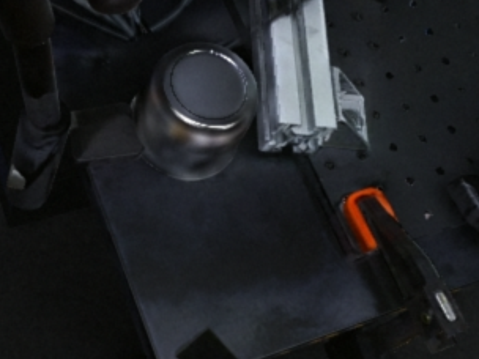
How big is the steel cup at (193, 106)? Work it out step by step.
True span ≈ 8.9 cm
Endpoints: (159, 173), (225, 48)
Apparent span = sqrt((225 - 159)^2 + (173 - 48)^2) = 141 px
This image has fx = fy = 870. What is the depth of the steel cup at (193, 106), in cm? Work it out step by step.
Depth = focal length * true span / apparent span = 870 * 8.9 / 141 = 54.9 cm
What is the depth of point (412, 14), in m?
0.646
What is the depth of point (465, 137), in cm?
60.9
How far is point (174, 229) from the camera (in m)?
0.543
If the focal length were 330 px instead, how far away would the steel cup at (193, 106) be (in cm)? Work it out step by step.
Depth = focal length * true span / apparent span = 330 * 8.9 / 141 = 20.8 cm
